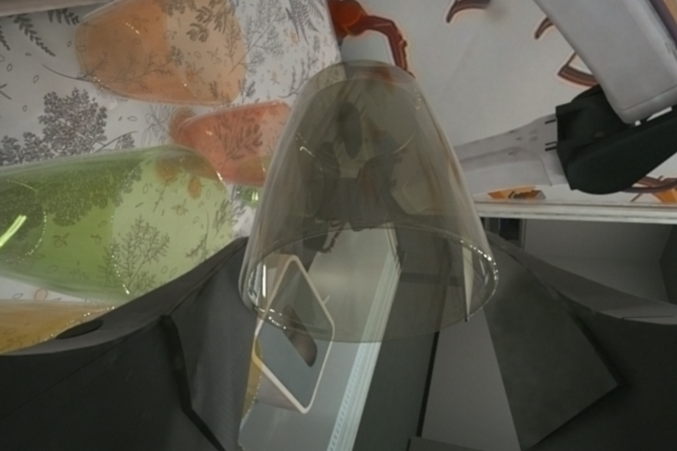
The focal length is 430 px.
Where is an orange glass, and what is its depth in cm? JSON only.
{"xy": [135, 35], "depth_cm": 27.1}
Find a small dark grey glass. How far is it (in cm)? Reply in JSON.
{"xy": [351, 200], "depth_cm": 10.2}
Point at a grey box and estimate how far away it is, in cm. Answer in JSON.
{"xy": [270, 385], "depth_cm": 46.6}
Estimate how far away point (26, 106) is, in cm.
27.5
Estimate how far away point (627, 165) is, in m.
0.40
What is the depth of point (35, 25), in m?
0.28
